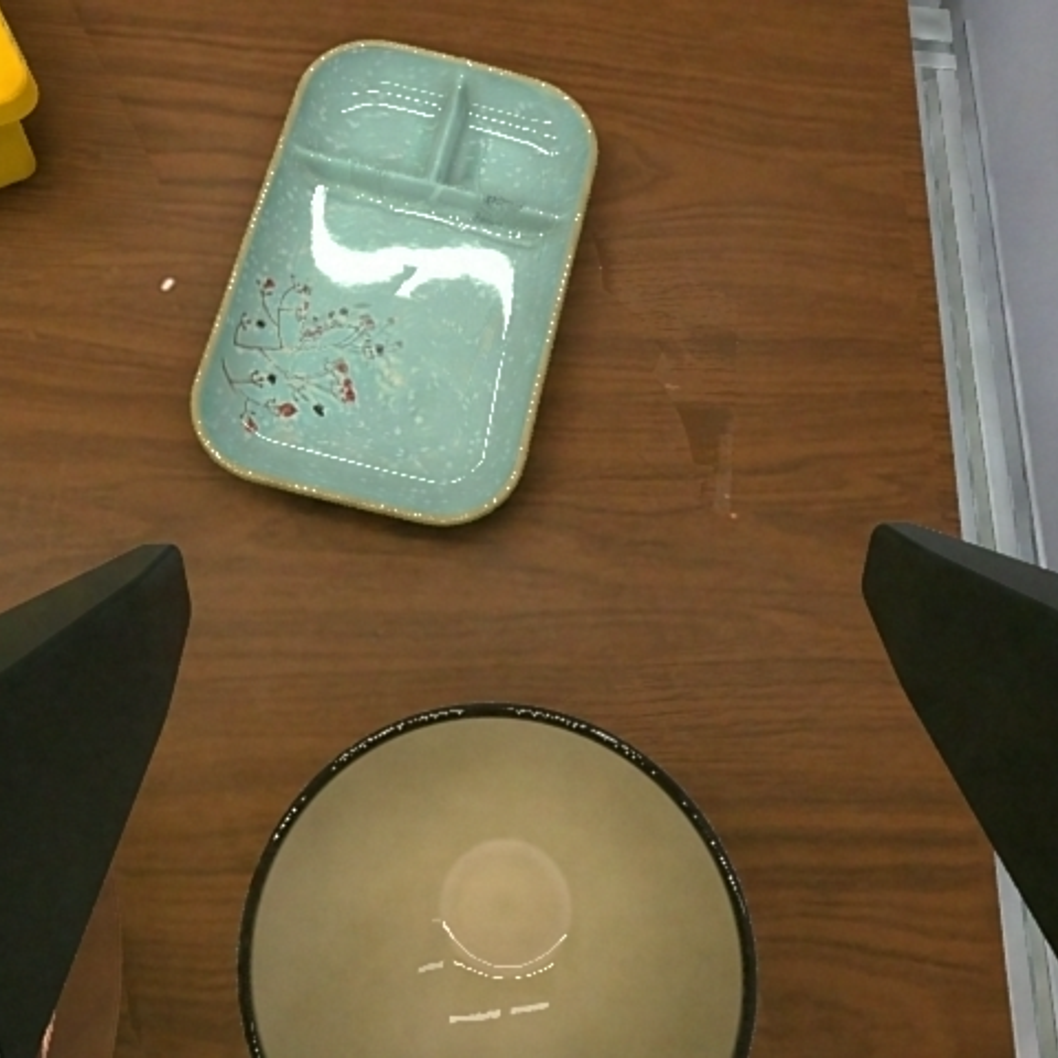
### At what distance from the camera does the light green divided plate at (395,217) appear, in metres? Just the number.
0.40

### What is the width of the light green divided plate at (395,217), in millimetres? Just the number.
136

